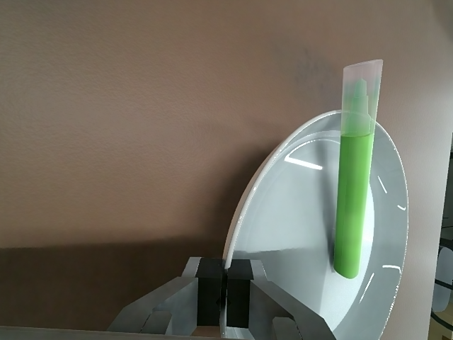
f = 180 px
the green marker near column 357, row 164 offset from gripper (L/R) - right by 7 centimeters
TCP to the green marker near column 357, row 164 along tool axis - 2 centimeters
